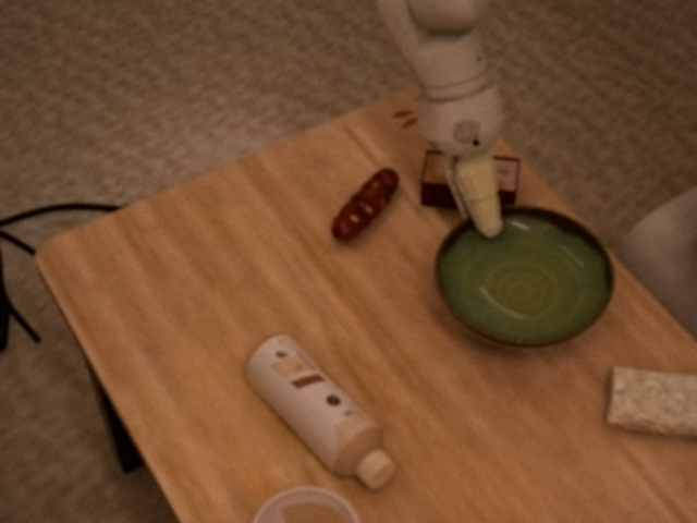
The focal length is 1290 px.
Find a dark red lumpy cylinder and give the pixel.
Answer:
[370,196]

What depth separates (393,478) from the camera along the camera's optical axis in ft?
4.492

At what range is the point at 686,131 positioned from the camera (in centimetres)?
234.5

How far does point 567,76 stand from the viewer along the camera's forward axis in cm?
244.7

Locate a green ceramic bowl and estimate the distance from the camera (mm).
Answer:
(525, 276), 1480 mm

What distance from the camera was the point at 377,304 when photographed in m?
1.523

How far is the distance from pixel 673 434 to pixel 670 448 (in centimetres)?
1.6

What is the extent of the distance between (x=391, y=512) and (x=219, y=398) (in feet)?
0.785

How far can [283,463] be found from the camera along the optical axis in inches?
54.49

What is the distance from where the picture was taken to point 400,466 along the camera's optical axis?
1.379 metres

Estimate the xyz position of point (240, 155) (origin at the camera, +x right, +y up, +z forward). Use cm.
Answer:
(-19.6, 19.2, 232.8)

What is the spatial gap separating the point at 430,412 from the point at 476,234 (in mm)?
220

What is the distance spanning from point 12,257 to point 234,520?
992 millimetres

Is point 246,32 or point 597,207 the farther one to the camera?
point 246,32

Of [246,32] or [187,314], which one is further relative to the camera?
[246,32]

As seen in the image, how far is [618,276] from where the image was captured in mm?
1544

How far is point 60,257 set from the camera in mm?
1581

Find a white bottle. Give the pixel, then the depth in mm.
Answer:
(354, 436), 1327 mm

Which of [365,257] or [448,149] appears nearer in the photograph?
[448,149]

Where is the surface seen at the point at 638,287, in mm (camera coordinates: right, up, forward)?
(345, -30, 1532)

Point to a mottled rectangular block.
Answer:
(645, 392)
